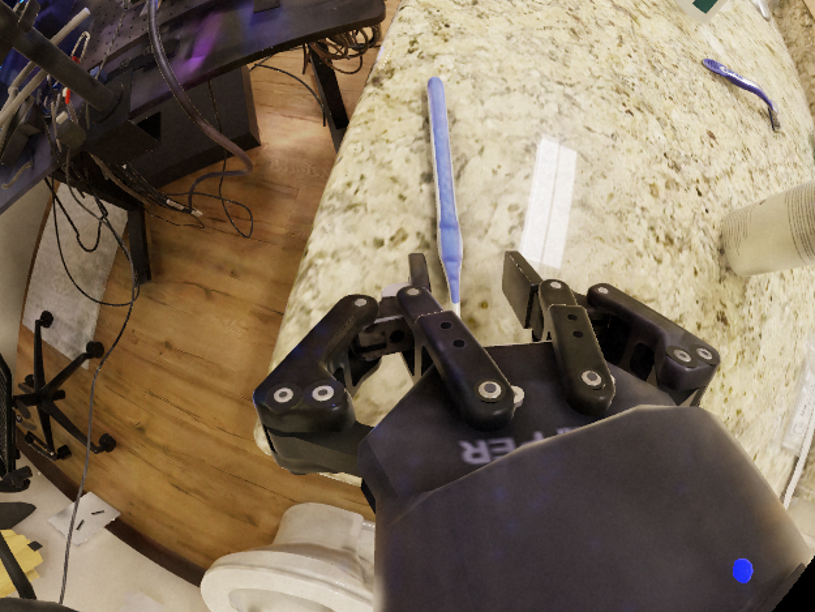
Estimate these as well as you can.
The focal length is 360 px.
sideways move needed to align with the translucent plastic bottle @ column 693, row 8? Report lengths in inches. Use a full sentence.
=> Taken left-right from the claw, the translucent plastic bottle @ column 693, row 8 is located 11.2 inches to the right.
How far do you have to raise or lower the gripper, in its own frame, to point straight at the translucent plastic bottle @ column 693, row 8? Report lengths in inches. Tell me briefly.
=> The gripper should go 9.4 inches up.
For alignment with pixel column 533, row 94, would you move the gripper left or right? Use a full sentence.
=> To bring the tool in line with pixel column 533, row 94, nudge it right.
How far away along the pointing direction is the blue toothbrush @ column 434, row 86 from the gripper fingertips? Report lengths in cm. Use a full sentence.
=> Projected onto the approach axis, the distance from the fingertips to the blue toothbrush @ column 434, row 86 comes to 6.2 centimeters.
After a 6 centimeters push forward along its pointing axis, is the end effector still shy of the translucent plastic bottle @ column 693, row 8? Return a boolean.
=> true
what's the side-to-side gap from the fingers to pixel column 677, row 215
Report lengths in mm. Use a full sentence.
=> The off-center distance of pixel column 677, row 215 from the gripper centerline is 164 millimeters to the right.
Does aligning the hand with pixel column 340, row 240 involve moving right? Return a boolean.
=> false
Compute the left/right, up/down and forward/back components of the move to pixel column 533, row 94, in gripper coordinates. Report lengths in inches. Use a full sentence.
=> The gripper should go 2.3 inches to the right, 3.6 inches up and 3.0 inches forward.
